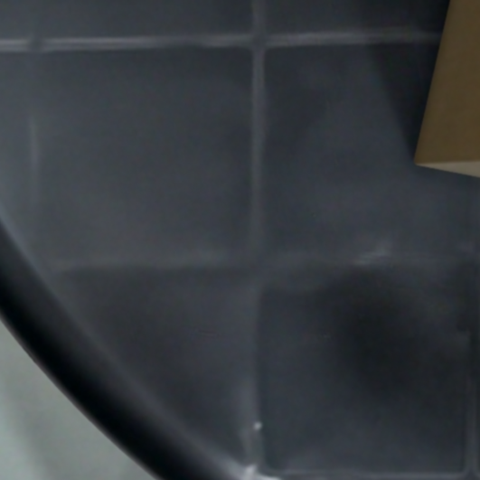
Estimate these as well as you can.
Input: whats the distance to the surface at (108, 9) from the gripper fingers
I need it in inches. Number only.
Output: 15.4
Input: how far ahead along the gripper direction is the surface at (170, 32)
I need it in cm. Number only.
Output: 37.8
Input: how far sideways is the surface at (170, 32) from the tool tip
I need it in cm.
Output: 3.7 to the right
